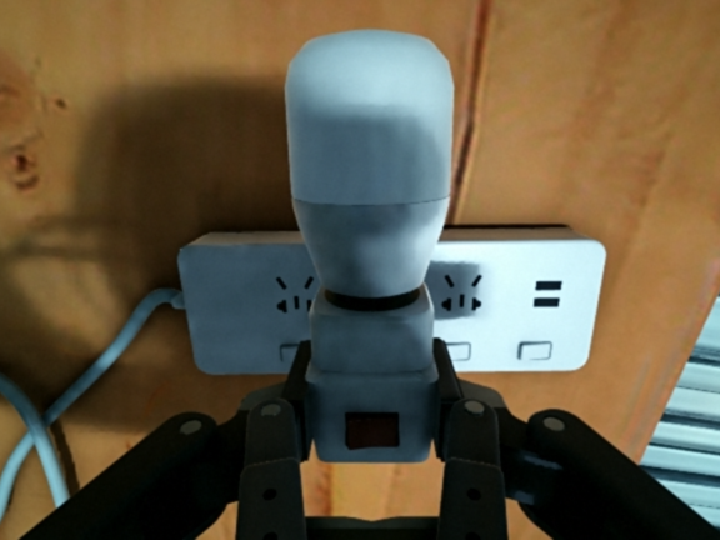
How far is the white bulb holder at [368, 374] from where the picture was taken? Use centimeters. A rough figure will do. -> 12cm.
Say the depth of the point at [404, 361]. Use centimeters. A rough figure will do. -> 12cm.
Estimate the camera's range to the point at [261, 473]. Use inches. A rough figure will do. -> 3in.
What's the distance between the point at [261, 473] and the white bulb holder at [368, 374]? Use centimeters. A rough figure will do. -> 4cm.
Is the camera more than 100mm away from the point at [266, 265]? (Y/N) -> Y.
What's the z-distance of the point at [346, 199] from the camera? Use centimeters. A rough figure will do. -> 10cm.
